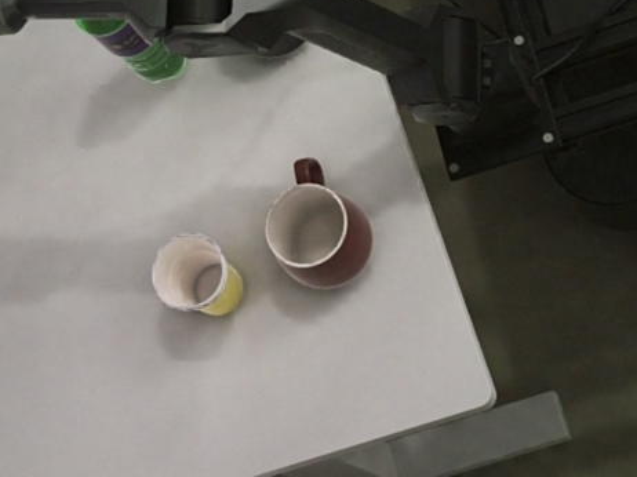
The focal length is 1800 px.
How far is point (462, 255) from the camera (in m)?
2.511
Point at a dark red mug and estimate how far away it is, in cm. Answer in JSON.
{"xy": [328, 247], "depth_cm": 172.8}
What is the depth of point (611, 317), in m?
2.417
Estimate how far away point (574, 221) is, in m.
2.468
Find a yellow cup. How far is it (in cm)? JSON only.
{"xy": [235, 288], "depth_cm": 172.7}
